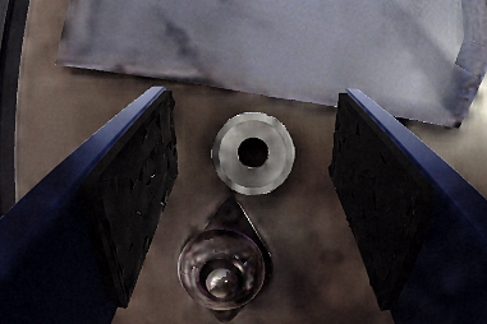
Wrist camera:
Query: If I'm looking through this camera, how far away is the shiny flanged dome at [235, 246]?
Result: around 10.5 cm
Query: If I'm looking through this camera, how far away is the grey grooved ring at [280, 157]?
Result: around 10.2 cm
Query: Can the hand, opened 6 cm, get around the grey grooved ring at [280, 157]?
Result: yes
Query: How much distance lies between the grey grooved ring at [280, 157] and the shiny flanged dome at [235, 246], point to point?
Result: around 3.2 cm
